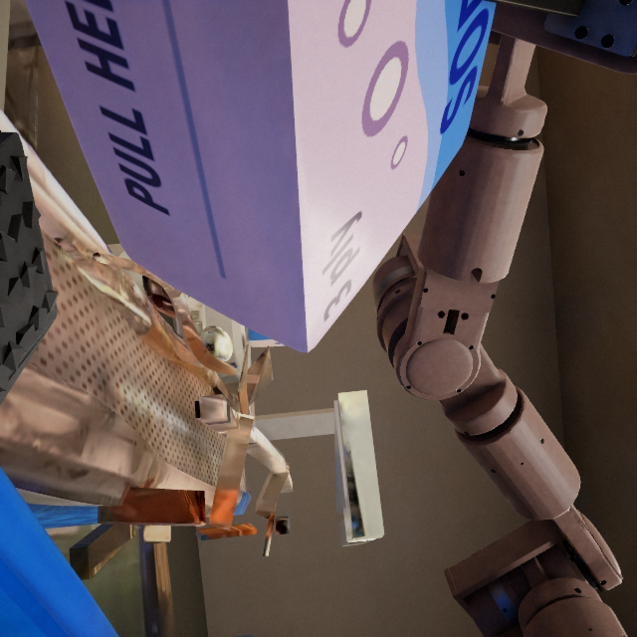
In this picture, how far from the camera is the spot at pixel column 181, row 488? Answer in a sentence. It's about 0.846 m away.
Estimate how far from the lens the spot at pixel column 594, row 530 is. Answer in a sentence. The spot at pixel column 594, row 530 sits about 0.771 m away.
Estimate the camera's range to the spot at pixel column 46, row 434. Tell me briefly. About 0.451 m from the camera.
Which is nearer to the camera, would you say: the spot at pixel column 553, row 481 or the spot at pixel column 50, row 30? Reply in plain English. The spot at pixel column 50, row 30, by the look of it.
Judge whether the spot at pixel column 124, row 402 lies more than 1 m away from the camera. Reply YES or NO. NO
